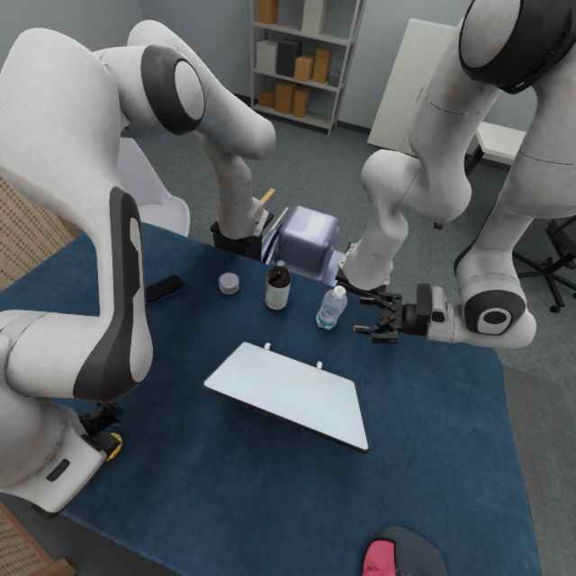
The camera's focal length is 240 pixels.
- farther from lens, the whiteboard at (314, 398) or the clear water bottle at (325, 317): clear water bottle
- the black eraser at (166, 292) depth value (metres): 0.697
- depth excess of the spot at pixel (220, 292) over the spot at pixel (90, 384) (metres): 0.492
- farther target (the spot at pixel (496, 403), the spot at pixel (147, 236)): spot at pixel (147, 236)
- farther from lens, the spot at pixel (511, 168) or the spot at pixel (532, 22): spot at pixel (511, 168)
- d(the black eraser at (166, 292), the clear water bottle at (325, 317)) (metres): 0.463
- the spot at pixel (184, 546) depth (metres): 0.417
